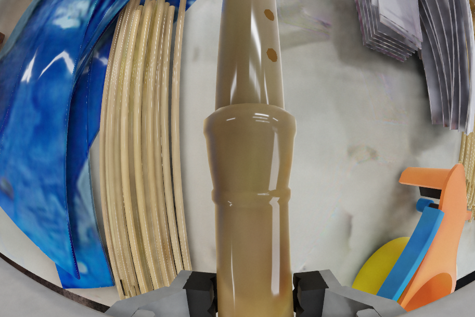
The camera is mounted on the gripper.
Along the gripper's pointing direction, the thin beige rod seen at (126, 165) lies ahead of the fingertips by 0.060 m.
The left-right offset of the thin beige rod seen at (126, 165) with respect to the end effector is 0.095 m left.
